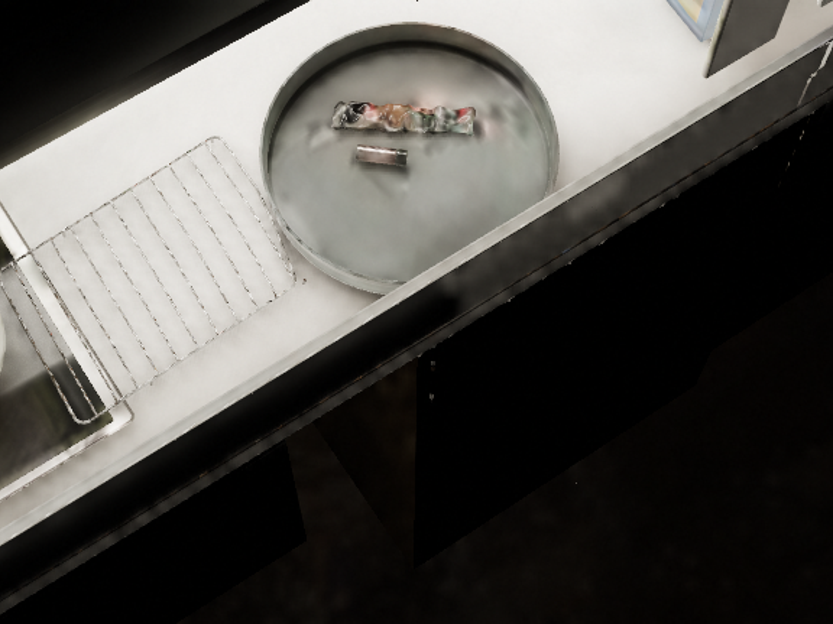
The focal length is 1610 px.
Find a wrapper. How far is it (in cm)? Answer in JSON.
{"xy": [356, 116], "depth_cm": 142.2}
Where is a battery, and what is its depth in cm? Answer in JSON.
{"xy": [373, 155], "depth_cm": 139.8}
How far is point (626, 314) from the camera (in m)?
1.66
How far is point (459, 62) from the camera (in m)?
1.45
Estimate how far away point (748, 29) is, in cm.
120.5
